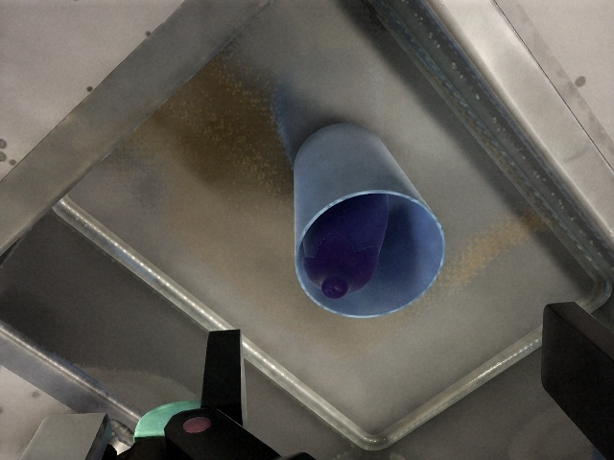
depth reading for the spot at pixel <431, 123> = 0.278 m
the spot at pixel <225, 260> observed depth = 0.302 m
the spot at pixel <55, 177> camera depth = 0.199 m
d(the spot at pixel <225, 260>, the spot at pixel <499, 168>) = 0.120 m
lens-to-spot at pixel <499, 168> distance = 0.292 m
